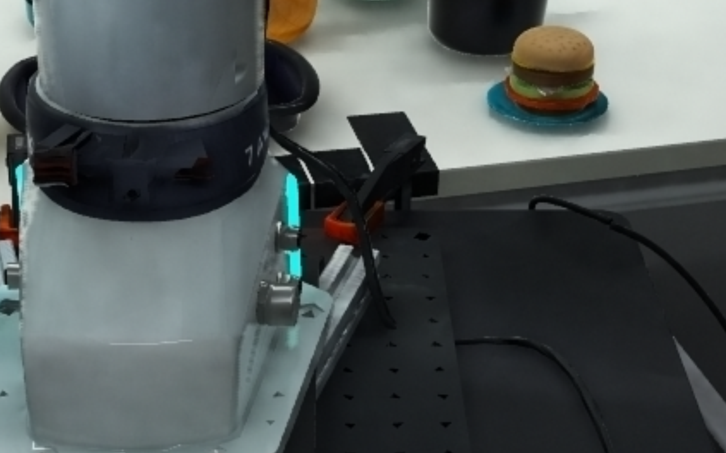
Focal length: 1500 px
Determine whether the spot at x=661, y=64 is positioned at a distance of less than 68 centimetres from the camera. -> no
Determine whether the spot at x=534, y=157 is positioned at a distance of less than 70 centimetres from the camera. -> no
Determine whether the toy hamburger located at x=562, y=62 is positioned at a distance of less than 200 centimetres from the camera. -> yes
